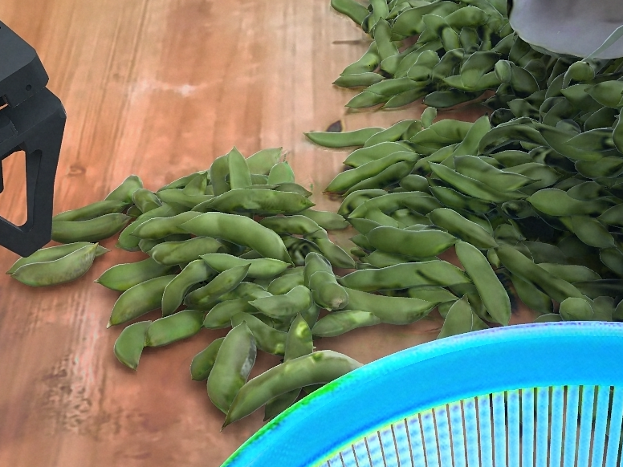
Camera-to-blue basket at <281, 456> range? Roughly 37.5 cm
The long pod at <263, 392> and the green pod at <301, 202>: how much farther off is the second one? Roughly 8.6 cm
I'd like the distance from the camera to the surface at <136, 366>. Roughly 52.1 cm
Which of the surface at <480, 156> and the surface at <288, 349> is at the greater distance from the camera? The surface at <480, 156>
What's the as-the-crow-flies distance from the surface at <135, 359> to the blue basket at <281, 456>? Roughly 16.3 cm
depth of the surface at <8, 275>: Roughly 57.6 cm
